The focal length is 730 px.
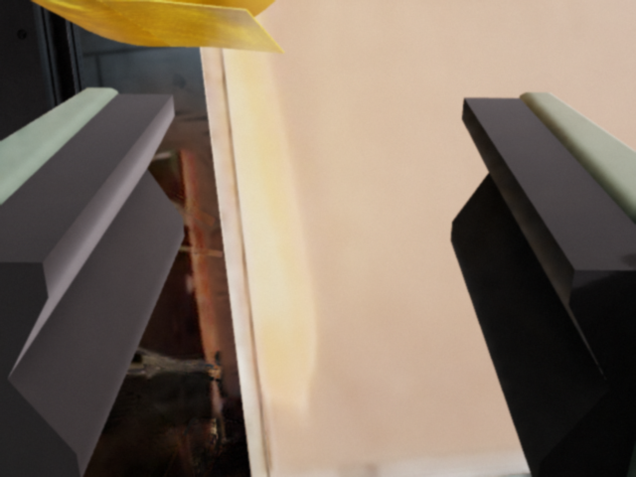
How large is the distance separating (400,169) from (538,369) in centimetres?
19.6

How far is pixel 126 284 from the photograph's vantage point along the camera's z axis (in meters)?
0.082

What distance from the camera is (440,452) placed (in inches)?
10.70

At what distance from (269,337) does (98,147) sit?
0.196 metres

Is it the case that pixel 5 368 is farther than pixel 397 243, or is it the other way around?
pixel 397 243

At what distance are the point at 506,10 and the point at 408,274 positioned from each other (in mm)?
99

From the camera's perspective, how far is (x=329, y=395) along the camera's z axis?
27.0 cm

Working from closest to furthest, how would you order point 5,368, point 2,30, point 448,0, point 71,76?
point 5,368 → point 448,0 → point 2,30 → point 71,76

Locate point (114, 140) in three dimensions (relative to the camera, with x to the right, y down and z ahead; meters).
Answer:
(-0.022, -0.011, 0.080)

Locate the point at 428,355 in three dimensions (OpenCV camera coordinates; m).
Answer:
(0.041, 0.043, 0.268)

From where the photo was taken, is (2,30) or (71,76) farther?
(71,76)

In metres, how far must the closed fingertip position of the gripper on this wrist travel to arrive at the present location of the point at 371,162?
0.159

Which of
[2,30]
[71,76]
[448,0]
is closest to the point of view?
[448,0]

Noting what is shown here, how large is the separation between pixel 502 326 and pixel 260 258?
191mm

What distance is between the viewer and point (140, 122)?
0.086 m

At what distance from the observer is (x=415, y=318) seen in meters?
0.266

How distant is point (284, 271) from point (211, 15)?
0.142 metres

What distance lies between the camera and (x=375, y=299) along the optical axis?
0.266 meters

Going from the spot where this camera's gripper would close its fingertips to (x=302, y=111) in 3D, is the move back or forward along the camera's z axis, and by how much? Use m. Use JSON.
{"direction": "forward", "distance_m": 0.156}

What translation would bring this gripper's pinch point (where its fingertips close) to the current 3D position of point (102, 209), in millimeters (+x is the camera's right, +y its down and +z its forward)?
(-20, 7, -35)

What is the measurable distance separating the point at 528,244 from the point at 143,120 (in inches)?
1.85

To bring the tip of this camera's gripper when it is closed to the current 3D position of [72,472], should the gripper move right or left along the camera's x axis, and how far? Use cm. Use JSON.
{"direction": "left", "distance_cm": 2.1}

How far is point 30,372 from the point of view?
6.1 centimetres

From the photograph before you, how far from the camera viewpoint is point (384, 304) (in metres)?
0.266

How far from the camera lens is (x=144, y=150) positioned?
0.083 m

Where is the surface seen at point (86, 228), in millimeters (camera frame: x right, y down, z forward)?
(-20, -1, 64)
